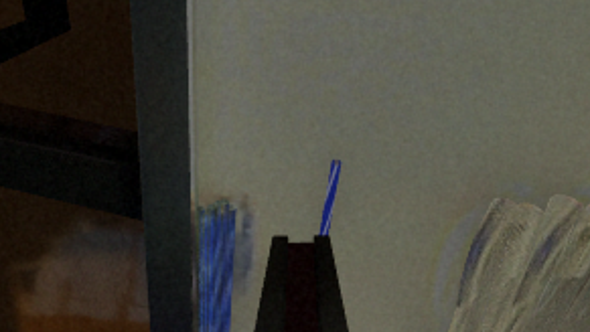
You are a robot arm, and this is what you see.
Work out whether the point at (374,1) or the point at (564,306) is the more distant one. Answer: The point at (564,306).
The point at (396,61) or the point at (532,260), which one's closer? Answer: That's the point at (396,61).
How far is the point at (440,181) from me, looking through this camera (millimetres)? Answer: Its depth is about 130 millimetres.
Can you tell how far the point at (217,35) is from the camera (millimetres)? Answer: Maybe 107 millimetres.
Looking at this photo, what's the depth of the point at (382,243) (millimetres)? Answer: Looks like 144 millimetres.
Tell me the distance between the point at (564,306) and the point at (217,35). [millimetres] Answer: Around 143 millimetres, point to point.
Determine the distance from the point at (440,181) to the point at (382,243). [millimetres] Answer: Approximately 31 millimetres.
